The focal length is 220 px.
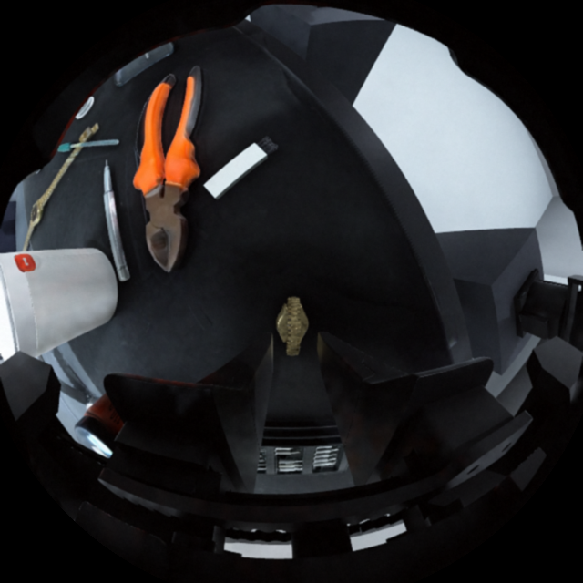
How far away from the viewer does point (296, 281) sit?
136 mm

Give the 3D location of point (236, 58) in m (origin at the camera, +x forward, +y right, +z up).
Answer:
(0.102, -0.046, 0.194)

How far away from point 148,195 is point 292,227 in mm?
97

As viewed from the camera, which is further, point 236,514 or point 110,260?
point 110,260

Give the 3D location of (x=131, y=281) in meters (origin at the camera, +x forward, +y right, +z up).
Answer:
(0.131, -0.118, 0.008)

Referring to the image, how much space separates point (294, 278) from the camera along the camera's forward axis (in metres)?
0.14

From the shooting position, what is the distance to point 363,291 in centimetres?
13.9

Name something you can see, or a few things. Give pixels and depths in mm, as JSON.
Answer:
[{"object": "silver precision screwdriver", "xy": [108, 200], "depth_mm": 111}, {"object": "orange handled pliers", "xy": [168, 217], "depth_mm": 113}, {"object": "white brush", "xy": [229, 172], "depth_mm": 117}, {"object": "small gold watch", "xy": [290, 322], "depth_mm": 115}, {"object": "white canister", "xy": [83, 293], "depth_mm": 93}]

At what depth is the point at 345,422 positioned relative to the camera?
0.07m

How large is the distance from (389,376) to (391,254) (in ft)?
0.33

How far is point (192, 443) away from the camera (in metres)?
0.03

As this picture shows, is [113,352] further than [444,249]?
No

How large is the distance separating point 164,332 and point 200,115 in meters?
0.16

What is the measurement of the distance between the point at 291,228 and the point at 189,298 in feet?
0.27

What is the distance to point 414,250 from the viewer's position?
0.14m

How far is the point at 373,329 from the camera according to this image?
0.14 m

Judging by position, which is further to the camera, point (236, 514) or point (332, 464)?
point (332, 464)

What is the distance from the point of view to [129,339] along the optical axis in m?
0.14
